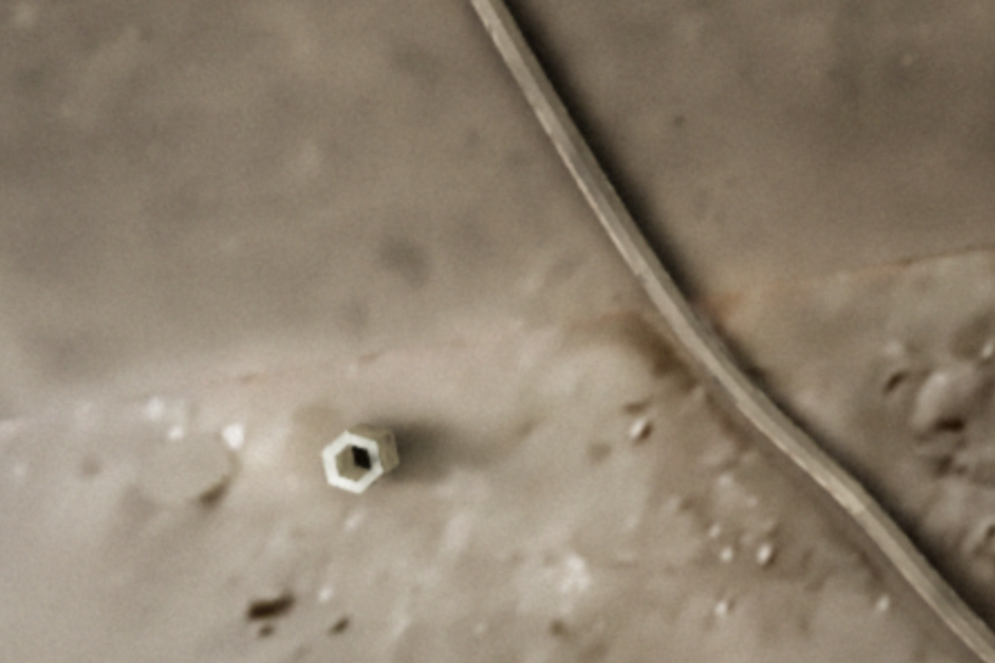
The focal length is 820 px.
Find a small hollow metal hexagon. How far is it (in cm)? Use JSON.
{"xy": [355, 480], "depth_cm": 29.2}
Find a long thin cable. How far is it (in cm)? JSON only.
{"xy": [704, 348], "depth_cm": 30.5}
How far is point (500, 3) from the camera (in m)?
0.30
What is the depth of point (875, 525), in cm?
30.8
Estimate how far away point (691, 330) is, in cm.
30.5
